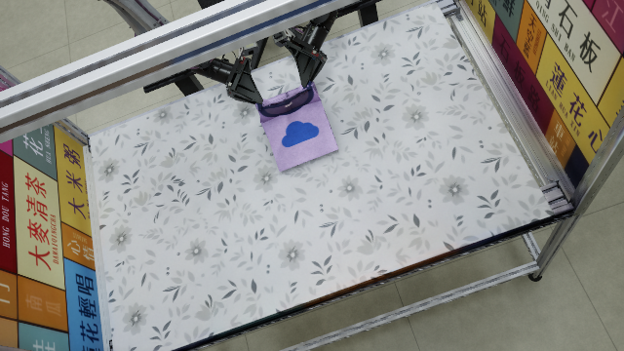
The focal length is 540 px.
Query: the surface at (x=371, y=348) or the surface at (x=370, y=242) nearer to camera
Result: The closer one is the surface at (x=370, y=242).
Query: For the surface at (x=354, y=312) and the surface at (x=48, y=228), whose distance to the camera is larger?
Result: It's the surface at (x=354, y=312).
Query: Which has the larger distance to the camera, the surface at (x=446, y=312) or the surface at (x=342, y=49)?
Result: The surface at (x=446, y=312) is farther.
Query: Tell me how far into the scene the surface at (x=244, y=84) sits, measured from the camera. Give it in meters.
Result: Somewhere near 1.39 metres.
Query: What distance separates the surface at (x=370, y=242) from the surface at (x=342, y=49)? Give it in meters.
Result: Around 0.59 metres.
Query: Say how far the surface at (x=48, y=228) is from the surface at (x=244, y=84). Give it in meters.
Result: It's about 0.61 metres.
